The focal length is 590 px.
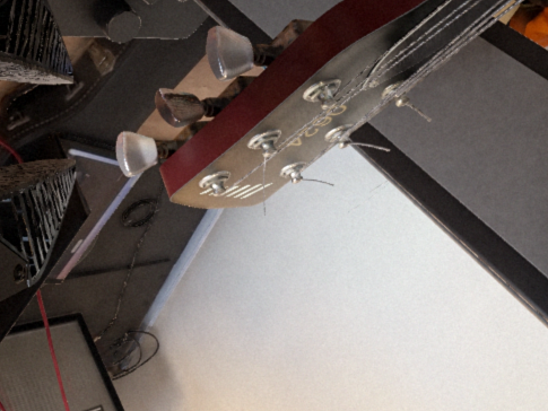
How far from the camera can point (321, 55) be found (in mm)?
185

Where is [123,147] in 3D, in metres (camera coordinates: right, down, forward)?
(-0.061, -0.024, 0.235)

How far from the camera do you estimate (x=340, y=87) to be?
0.682 ft

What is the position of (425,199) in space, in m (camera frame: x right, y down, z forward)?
(0.109, -0.006, 0.424)

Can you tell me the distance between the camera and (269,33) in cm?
52.1

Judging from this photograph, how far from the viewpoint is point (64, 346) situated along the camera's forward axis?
5.540 ft

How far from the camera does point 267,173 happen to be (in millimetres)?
275

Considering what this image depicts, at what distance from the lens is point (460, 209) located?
16.21 inches

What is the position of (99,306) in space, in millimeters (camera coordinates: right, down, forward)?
(-530, 298, 1840)

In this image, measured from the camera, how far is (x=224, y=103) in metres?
0.228

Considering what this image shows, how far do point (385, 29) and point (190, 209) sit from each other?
163.8 cm

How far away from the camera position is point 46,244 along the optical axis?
0.165 metres

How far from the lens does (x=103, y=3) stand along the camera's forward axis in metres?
0.794
